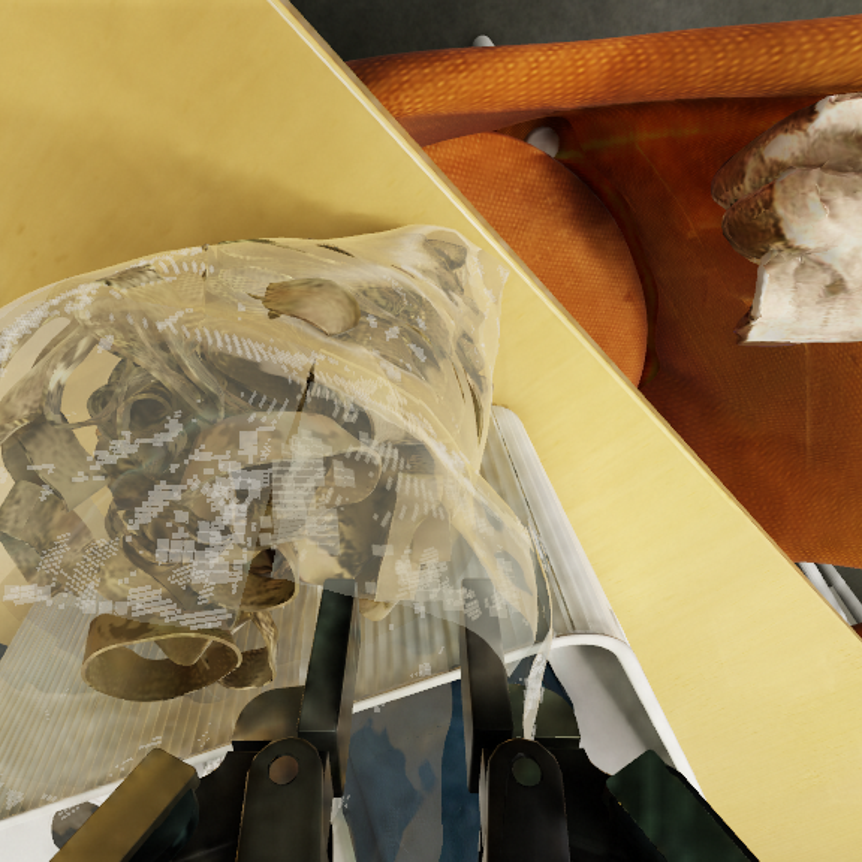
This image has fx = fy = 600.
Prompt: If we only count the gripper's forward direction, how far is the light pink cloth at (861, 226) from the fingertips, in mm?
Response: 209

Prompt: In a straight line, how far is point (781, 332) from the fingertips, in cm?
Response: 39.0

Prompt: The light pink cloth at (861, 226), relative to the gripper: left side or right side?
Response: right

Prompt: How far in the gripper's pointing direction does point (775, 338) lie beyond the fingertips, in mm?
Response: 300

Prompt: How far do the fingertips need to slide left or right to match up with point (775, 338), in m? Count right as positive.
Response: 0.259

